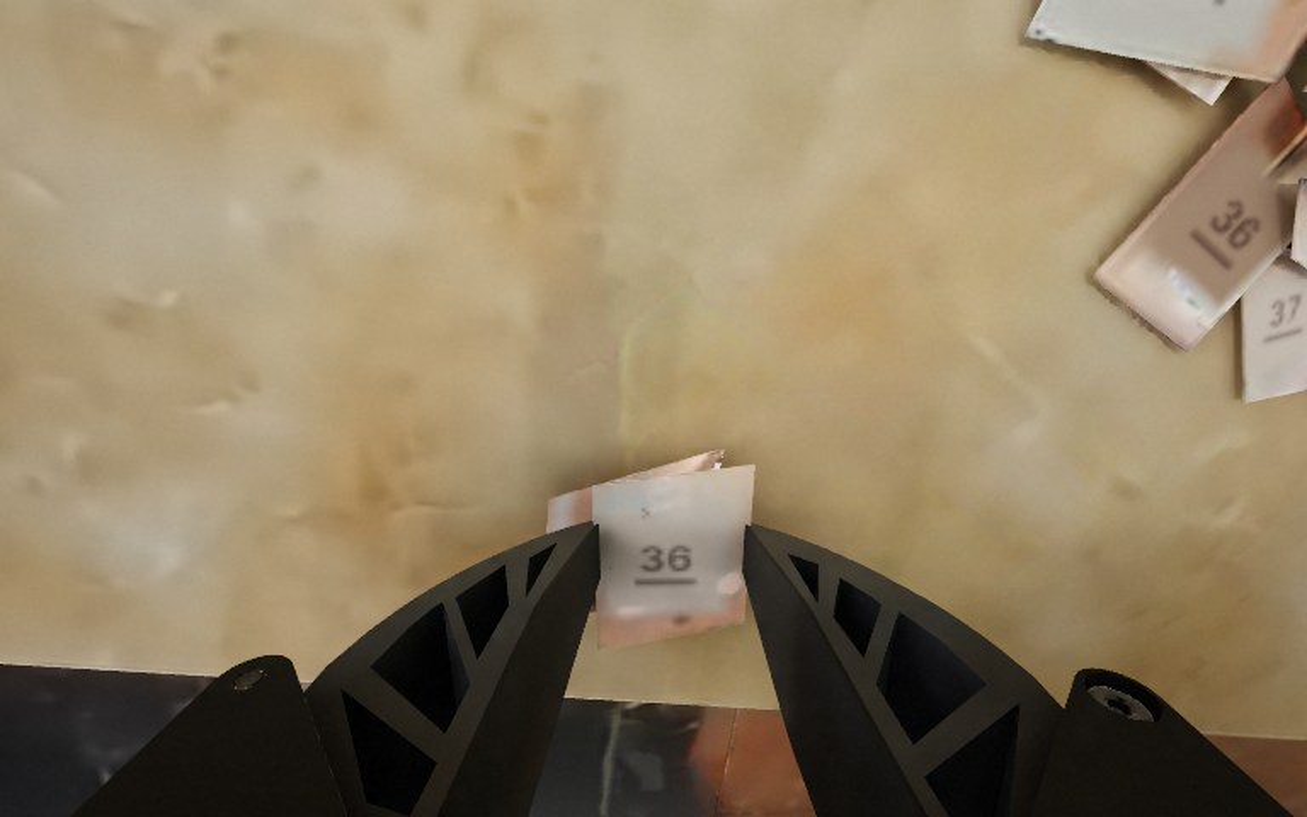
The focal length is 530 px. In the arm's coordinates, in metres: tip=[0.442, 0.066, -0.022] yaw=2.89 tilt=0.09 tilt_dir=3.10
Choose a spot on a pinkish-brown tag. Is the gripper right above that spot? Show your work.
Pinkish-brown tag: at (1263, 150)
Going straight down, the gripper lands at: (664, 525)
Offset right in the image ≈ 0.131 m
Offset up in the image ≈ 0.087 m
Image right, in the arm's axes = (cos(yaw), sin(yaw)) = (cos(2.89), sin(2.89)) = (-0.969, 0.249)
Image up, in the arm's axes = (-sin(yaw), cos(yaw)) = (-0.249, -0.969)
Move = offset right · image right + offset up · image up = 0.131 · (-0.969, 0.249) + 0.087 · (-0.249, -0.969) = (-0.149, -0.052) m
Goal = tip + move = (0.442, 0.066) + (-0.149, -0.052) = (0.293, 0.014) m
Length of the move = √((-0.149)² + (-0.052)²) = 0.158 m
Lined up (within 0.02 m)? 0.158 ≥ 0.02, so no
